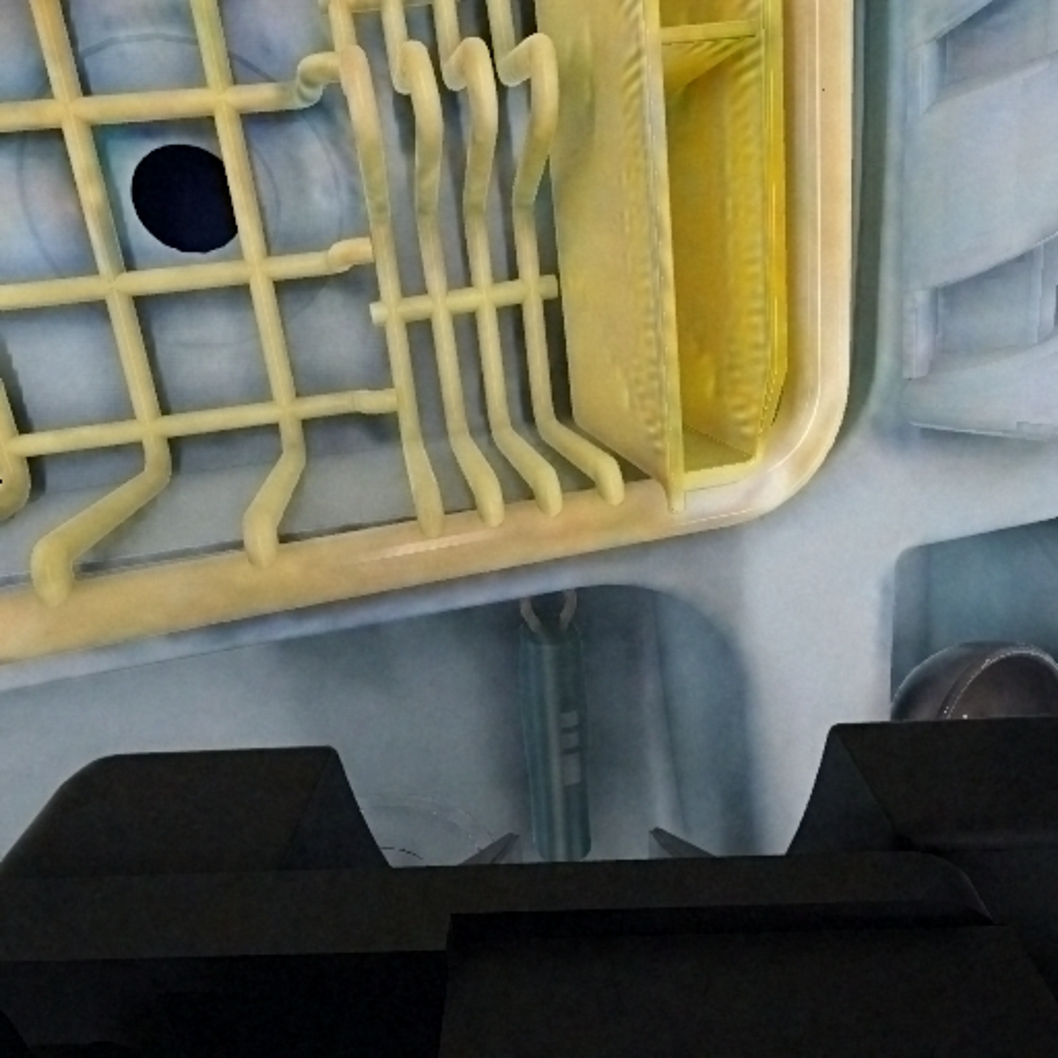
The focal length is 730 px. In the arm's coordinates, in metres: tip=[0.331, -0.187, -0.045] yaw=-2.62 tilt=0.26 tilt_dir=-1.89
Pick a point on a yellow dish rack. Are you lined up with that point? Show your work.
Yellow dish rack: pixel (716, 98)
Spot straight below the gripper: (568, 801)
Gap right in the picture ≈ 0.019 m
Gap up in the picture ≈ 0.136 m
Picture right, in the arm's axes = (cos(yaw), sin(yaw)) = (cos(-2.62), sin(-2.62)) = (-0.867, -0.498)
Picture up, in the arm's axes = (-sin(yaw), cos(yaw)) = (0.498, -0.867)
Move = gap right × picture right + gap up × picture up = 0.019 × (-0.867, -0.498) + 0.136 × (0.498, -0.867) = (0.051, -0.127) m
New position = tip + move = (0.331, -0.187) + (0.051, -0.127) = (0.382, -0.314) m
Length of the move = √(0.051² + (-0.127)²) = 0.137 m
Lined up (within 0.02 m)? 0.137 ≥ 0.02, so no
